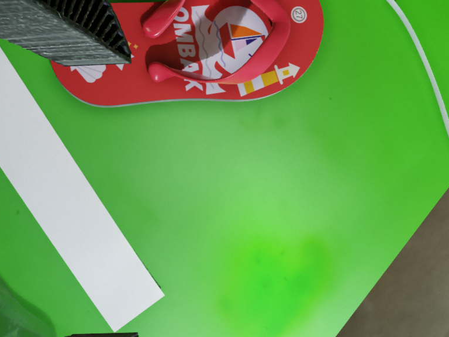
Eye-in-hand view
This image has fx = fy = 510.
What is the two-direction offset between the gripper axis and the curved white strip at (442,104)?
15.6 cm right / 6.9 cm up
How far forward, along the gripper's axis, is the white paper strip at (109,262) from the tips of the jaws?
around 11.2 cm
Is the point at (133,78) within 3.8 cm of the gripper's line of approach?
no
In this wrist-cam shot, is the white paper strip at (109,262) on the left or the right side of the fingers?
left
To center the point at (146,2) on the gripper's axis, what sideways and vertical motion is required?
3.7 cm left / 11.7 cm up
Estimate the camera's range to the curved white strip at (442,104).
around 39.8 cm
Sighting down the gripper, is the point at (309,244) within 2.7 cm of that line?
no
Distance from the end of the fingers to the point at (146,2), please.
around 16.2 cm
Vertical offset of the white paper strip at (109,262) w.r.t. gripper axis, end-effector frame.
4.2 cm down
